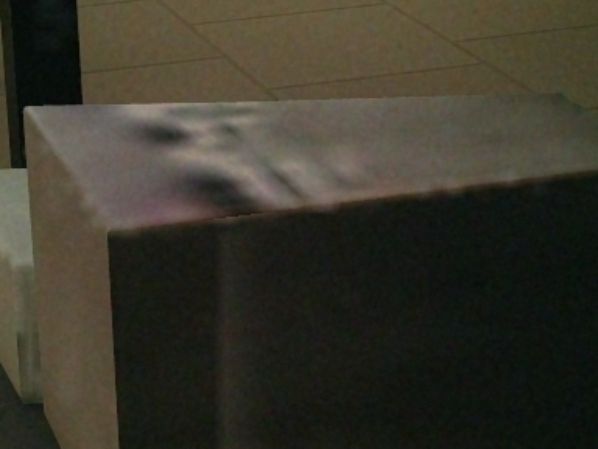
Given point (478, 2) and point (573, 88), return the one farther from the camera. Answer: point (478, 2)
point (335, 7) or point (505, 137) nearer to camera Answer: point (505, 137)
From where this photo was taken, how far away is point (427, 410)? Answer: 0.42 meters
